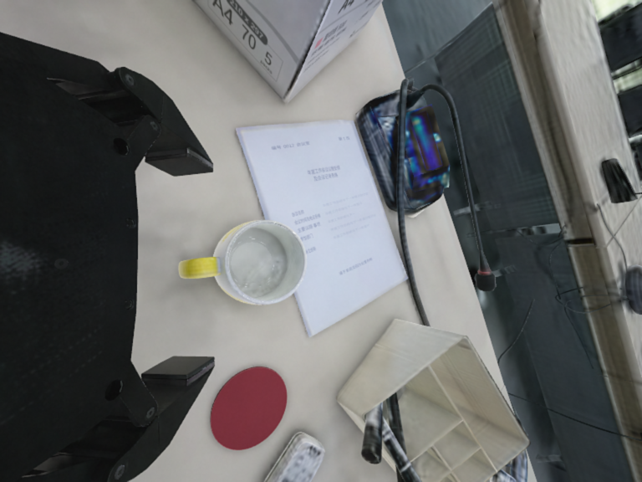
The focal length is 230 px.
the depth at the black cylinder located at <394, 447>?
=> ~28.8 cm
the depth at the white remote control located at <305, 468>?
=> ~28.0 cm
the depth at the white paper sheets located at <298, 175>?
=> ~34.0 cm
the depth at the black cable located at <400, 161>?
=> ~38.6 cm
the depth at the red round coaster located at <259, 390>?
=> ~28.5 cm
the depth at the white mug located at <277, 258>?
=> ~30.7 cm
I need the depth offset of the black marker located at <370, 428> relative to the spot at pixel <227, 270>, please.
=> ~6.5 cm
